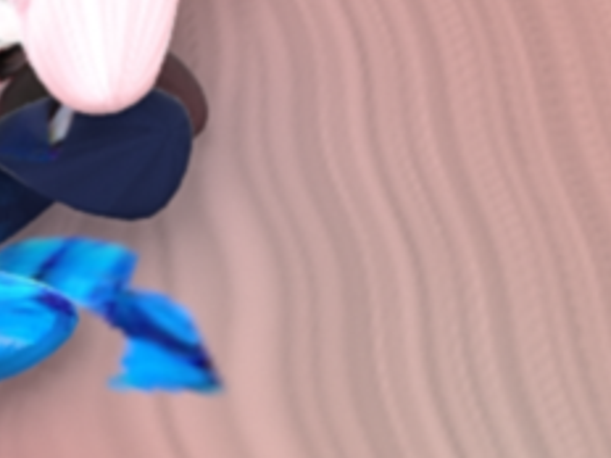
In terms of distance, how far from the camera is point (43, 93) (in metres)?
0.71

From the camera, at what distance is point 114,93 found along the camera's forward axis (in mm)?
622

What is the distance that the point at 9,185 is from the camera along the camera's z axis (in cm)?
66.9

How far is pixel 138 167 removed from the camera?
2.006ft

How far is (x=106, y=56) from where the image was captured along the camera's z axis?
621 millimetres

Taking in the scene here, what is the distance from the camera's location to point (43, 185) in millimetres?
621

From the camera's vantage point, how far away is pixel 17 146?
645 mm

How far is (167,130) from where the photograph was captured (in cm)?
62.3
